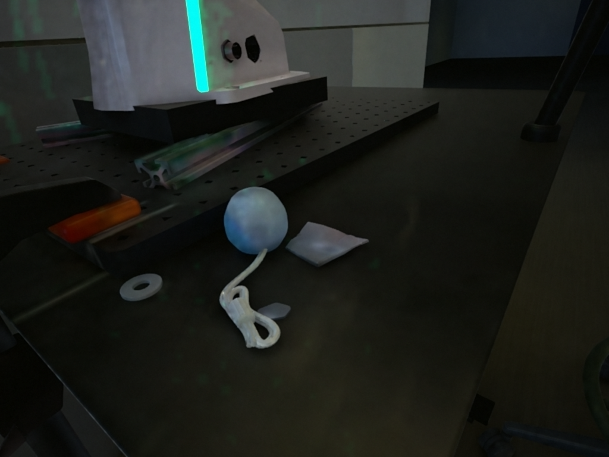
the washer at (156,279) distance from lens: 6.7 in
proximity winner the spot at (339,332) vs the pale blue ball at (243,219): The spot at (339,332)
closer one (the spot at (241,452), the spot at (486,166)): The spot at (241,452)
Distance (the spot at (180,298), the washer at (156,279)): 0.8 in
